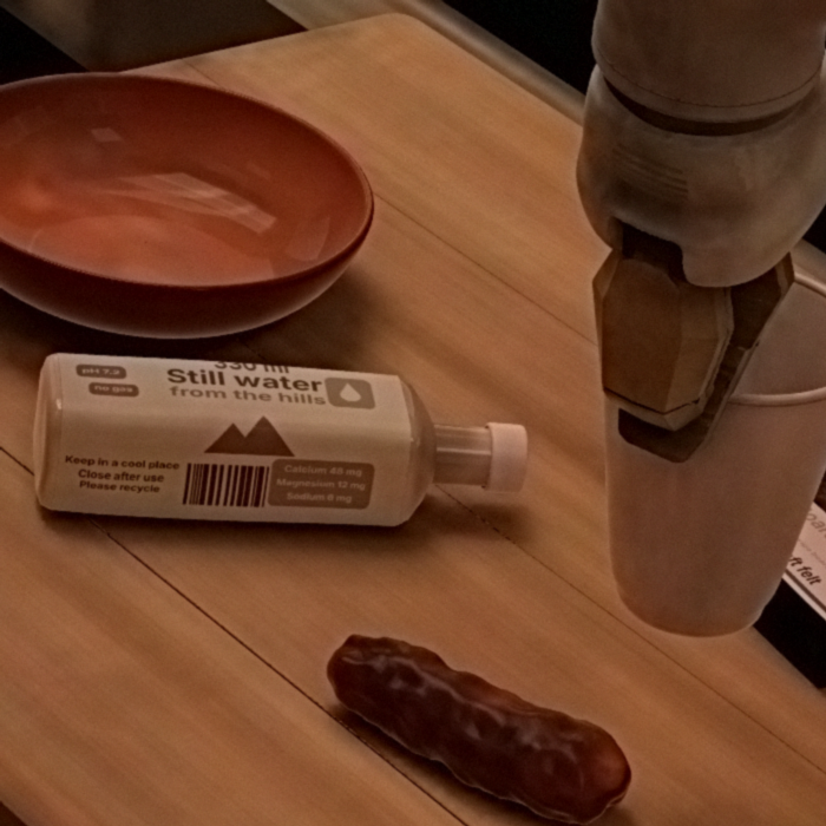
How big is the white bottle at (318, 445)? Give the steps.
Actual span ≈ 19.7 cm
Opposite edges: (34, 431), (490, 455)
Apparent span = √((490 − 34)² + (455 − 431)²) = 457 px
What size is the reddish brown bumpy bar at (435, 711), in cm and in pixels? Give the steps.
Actual span ≈ 13.2 cm
Opposite edges: (328, 663), (624, 796)
Apparent span = √((624 − 328)² + (796 − 663)²) = 325 px
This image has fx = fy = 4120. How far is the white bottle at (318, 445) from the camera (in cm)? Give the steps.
Distance from the camera = focal length × actual span / apparent span = 4120 × 19.7 / 457 = 177.6 cm
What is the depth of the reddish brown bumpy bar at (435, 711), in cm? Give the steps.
Distance from the camera = focal length × actual span / apparent span = 4120 × 13.2 / 325 = 167.3 cm
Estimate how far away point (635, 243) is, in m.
1.430
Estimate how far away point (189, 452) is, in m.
1.725
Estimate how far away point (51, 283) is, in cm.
181.0
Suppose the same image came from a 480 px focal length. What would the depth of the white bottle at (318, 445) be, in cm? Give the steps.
Distance from the camera = focal length × actual span / apparent span = 480 × 19.7 / 457 = 20.7 cm
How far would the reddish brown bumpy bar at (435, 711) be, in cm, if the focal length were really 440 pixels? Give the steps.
Distance from the camera = focal length × actual span / apparent span = 440 × 13.2 / 325 = 17.9 cm
